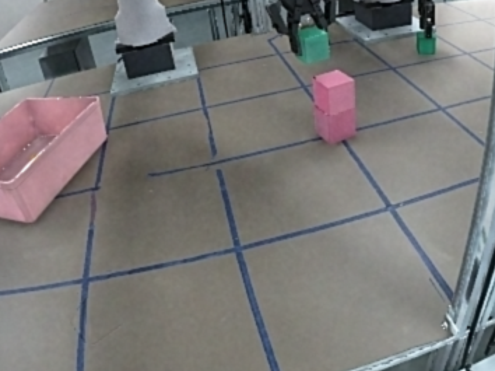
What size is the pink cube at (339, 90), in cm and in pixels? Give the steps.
Real size: about 8.2 cm
Edges: (314, 98), (355, 86)
Apparent size = sqrt((355 - 314)^2 + (98 - 86)^2) = 43 px
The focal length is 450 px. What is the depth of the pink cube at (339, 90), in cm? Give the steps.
Depth = focal length * real size / apparent size = 450 * 8.2 / 43 = 85.8 cm
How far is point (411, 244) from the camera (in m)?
0.601
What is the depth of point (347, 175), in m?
0.762
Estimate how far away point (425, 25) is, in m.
1.091
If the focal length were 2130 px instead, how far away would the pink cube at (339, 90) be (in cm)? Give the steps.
Depth = focal length * real size / apparent size = 2130 * 8.2 / 43 = 406.2 cm
